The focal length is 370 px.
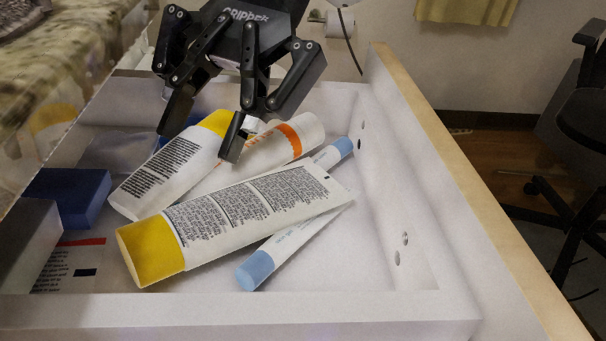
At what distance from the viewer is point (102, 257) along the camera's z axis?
0.769ft

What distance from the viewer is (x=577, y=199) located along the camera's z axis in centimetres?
148.8

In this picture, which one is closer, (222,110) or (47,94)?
(47,94)

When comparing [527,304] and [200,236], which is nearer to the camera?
[527,304]

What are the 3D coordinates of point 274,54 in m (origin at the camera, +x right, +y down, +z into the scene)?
(-0.022, -0.089, 0.283)

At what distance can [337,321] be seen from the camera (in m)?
0.163

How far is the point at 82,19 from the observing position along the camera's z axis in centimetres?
22.3

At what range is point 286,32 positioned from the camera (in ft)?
0.891

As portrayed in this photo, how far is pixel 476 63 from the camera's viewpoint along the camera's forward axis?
1.639 meters

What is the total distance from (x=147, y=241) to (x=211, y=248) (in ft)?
0.121

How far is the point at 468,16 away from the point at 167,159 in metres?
1.488

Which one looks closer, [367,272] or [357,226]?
[367,272]

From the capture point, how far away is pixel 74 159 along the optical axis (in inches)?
12.04

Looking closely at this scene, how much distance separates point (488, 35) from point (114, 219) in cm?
170.5

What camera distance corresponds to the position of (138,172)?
10.58 inches

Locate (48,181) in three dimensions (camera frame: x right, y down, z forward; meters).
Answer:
(-0.181, 0.008, 0.262)

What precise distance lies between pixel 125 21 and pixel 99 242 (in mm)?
155

